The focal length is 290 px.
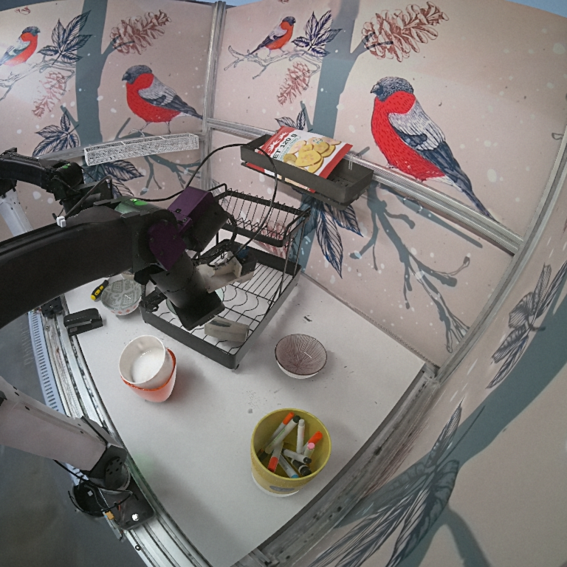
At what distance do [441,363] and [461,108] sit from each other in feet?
2.177

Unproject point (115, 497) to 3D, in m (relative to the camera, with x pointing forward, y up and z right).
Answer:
(0.330, -0.361, -0.283)

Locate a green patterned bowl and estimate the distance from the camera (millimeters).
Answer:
(117, 301), 712 millimeters

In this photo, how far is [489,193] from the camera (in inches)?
19.29

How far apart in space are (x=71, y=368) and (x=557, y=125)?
1.181m

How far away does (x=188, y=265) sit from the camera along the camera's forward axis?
0.347 meters

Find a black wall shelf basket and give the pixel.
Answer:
(352, 176)

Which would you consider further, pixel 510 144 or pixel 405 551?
pixel 510 144

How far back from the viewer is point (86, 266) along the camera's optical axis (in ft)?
0.670

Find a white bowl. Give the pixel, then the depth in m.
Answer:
[137, 363], 0.532 m

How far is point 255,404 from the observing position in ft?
1.850

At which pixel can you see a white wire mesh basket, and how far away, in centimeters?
(157, 150), 90.3 centimeters

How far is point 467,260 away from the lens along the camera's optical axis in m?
0.582

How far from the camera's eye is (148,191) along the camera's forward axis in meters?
1.078

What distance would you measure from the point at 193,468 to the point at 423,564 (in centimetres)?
45.5

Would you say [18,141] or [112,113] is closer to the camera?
[18,141]

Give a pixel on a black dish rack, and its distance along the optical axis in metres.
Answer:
[269, 258], 0.911 metres

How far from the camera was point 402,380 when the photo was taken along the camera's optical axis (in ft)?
2.148

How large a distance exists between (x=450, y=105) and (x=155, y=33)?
1013 millimetres

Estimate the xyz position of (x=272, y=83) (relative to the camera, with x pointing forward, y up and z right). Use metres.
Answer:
(0.801, 0.668, -0.036)

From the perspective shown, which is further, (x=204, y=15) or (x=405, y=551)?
(x=204, y=15)

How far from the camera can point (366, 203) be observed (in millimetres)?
748
